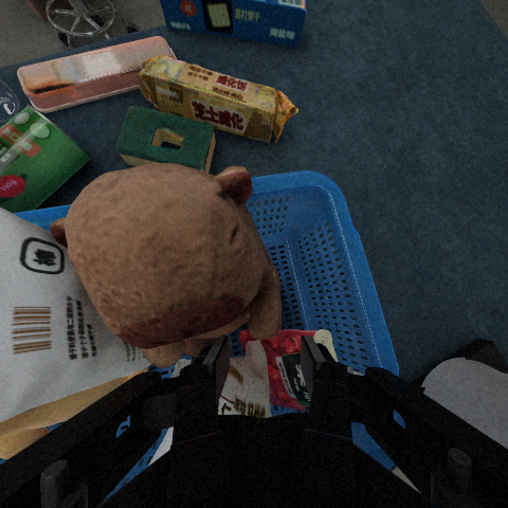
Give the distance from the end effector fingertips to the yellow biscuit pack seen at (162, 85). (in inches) 12.8 in.
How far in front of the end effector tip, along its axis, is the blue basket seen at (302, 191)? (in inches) 3.3 in.
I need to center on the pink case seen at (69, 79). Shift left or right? Left.
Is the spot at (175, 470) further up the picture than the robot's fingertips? No.
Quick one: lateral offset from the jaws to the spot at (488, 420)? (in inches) Right 8.4 in.
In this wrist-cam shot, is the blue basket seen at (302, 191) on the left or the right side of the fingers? Right.
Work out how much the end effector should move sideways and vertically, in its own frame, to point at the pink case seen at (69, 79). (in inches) Left 9.9 in / up 11.1 in.
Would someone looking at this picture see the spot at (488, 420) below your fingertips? Yes.
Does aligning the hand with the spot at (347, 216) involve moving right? Yes.
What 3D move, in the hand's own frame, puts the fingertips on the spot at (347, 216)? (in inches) Right 3.1 in / up 3.8 in / forward 3.0 in.
